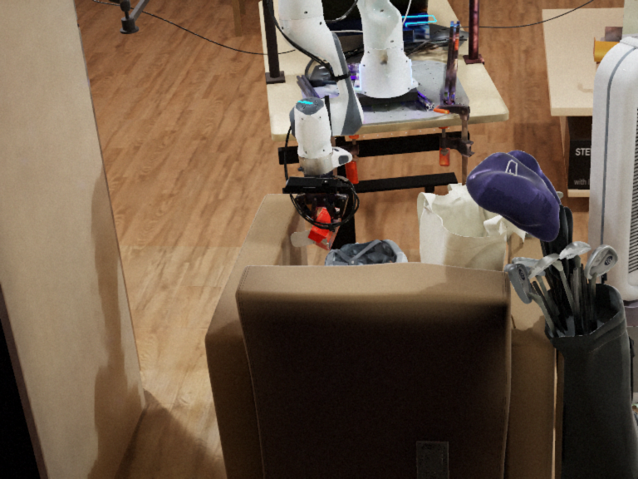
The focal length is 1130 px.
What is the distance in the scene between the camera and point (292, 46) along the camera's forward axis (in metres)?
2.799

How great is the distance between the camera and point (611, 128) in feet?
9.484

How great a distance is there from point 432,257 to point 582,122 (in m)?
1.768

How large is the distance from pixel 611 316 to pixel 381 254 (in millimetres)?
748

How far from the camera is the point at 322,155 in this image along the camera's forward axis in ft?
9.162

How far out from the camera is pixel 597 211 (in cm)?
304.7

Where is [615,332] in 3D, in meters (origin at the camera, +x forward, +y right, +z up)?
(2.326, 0.607, -0.190)

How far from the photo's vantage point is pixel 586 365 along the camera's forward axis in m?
2.343

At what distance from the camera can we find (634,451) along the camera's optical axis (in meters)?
2.469

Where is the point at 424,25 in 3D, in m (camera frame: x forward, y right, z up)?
(3.645, 0.340, 0.687)

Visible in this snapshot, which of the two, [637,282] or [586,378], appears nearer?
[586,378]

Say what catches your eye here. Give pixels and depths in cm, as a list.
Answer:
- iron club [519, 269]: 229.4 cm

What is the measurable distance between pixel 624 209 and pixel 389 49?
2.539 feet

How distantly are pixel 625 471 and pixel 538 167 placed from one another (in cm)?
69.8

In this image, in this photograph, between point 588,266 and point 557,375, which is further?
point 557,375

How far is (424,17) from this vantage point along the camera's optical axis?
11.923 feet

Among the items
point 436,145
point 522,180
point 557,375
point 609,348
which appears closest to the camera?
point 522,180

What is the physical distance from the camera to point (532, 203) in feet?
7.128
